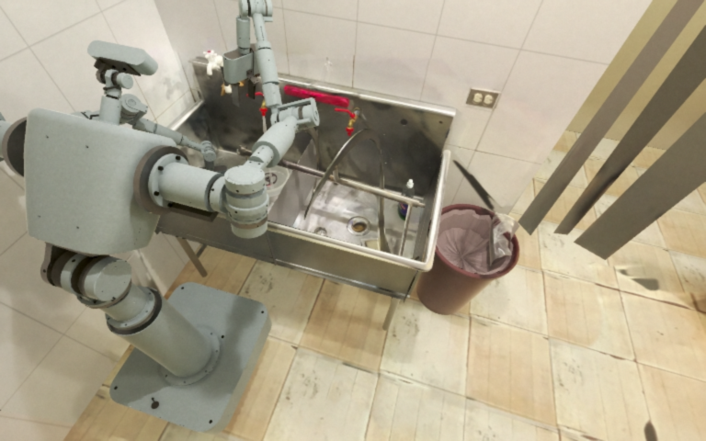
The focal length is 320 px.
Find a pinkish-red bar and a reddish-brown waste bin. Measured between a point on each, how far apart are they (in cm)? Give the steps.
Pinkish-red bar: pixel (328, 98), depth ≈ 145.3 cm
Reddish-brown waste bin: pixel (434, 292), depth ≈ 178.8 cm
Offset in the image plane ≈ 110.6 cm
Depth offset = 178.8 - 145.3 = 33.5 cm
Total distance = sqrt(offset in the image plane^2 + depth offset^2) = sqrt(110.6^2 + 33.5^2) = 115.6 cm
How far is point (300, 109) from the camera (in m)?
0.974
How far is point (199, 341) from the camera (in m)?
1.301
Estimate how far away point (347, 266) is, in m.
1.359
